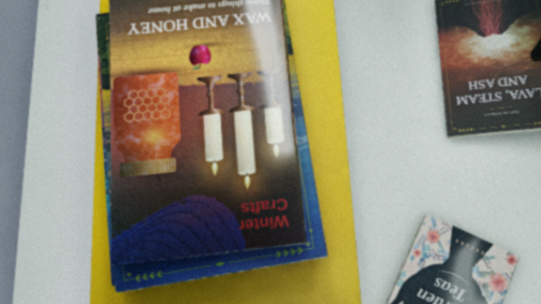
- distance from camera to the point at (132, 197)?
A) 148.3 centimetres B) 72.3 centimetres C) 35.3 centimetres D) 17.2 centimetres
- C
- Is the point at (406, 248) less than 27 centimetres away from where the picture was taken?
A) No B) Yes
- A
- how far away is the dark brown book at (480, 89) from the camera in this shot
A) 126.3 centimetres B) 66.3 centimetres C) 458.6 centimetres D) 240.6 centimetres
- B
